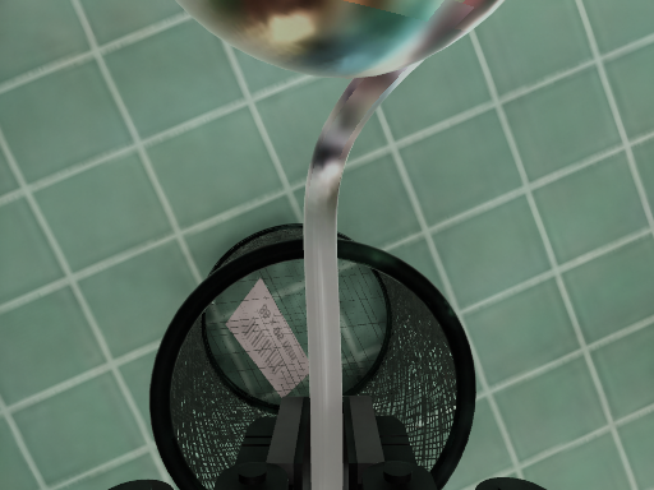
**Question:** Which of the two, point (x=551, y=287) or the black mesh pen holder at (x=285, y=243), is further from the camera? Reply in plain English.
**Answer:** Checking point (x=551, y=287) against the black mesh pen holder at (x=285, y=243), the farther from the camera turns out to be point (x=551, y=287).

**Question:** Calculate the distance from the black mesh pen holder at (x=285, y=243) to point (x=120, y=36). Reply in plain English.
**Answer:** Going straight from the black mesh pen holder at (x=285, y=243) to point (x=120, y=36) covers 5.3 in.

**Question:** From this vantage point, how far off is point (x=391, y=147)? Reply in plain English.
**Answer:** The estimated depth of point (x=391, y=147) from the camera is 10.4 in.

